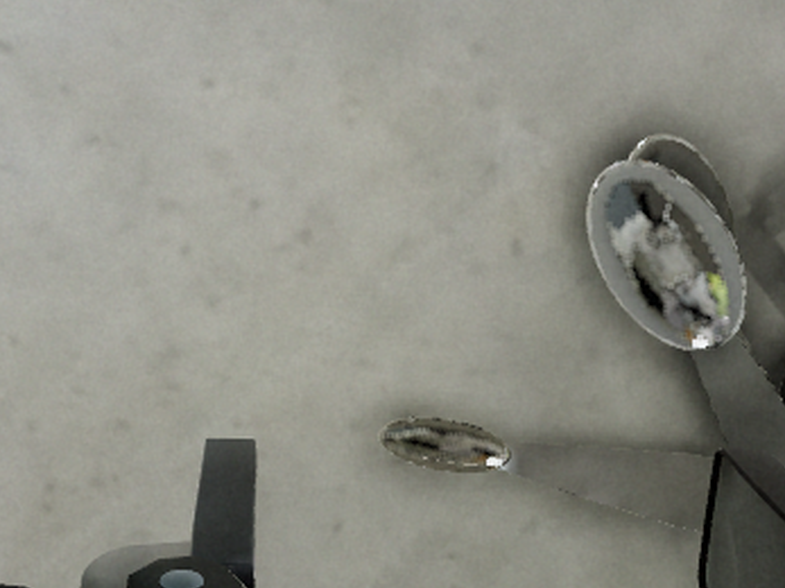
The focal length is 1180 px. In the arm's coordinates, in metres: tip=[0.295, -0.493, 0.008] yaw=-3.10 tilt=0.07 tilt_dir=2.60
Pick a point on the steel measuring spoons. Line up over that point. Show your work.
Steel measuring spoons: pixel (686, 229)
Going straight down, the gripper lands at: (378, 303)
Offset right in the picture ≈ 0.060 m
Offset up in the picture ≈ 0.020 m
Picture right, in the arm's axes = (cos(yaw), sin(yaw)) = (cos(-3.10), sin(-3.10)) = (-0.999, -0.042)
Picture up, in the arm's axes = (-sin(yaw), cos(yaw)) = (0.042, -0.999)
Move = offset right × picture right + offset up × picture up = 0.060 × (-0.999, -0.042) + 0.020 × (0.042, -0.999) = (-0.059, -0.023) m
New position = tip + move = (0.295, -0.493) + (-0.059, -0.023) = (0.236, -0.516) m
Distance to move = √((-0.059)² + (-0.023)²) = 0.063 m
Already lined up (within 0.02 m)? 0.063 ≥ 0.02, so no
